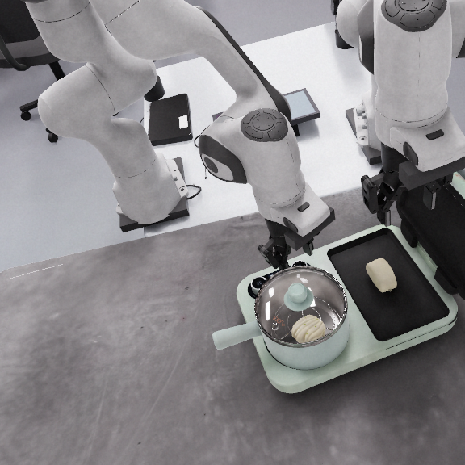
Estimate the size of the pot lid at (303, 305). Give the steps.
True size ≈ 15.6 cm
Opposite edges: (254, 305), (347, 305)
Size in pixels = 347 - 254 = 93 px
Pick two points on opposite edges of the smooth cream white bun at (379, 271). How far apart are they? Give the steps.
True size ≈ 6.3 cm
Opposite edges: (373, 260), (391, 290)
Size in pixels = √((391 - 373)² + (290 - 260)²) = 35 px
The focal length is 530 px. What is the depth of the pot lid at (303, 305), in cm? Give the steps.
Depth = focal length · true size / size in pixels = 530 · 15.6 / 93 = 88.9 cm
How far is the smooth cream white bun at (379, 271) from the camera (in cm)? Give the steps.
Depth = focal length · true size / size in pixels = 530 · 6.3 / 35 = 95.4 cm
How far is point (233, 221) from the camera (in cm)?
126.2
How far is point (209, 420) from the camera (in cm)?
95.4
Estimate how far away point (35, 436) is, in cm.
100.6
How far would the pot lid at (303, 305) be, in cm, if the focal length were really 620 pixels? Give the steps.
Depth = focal length · true size / size in pixels = 620 · 15.6 / 93 = 104.0 cm
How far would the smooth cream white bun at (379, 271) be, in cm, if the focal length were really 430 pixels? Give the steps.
Depth = focal length · true size / size in pixels = 430 · 6.3 / 35 = 77.4 cm
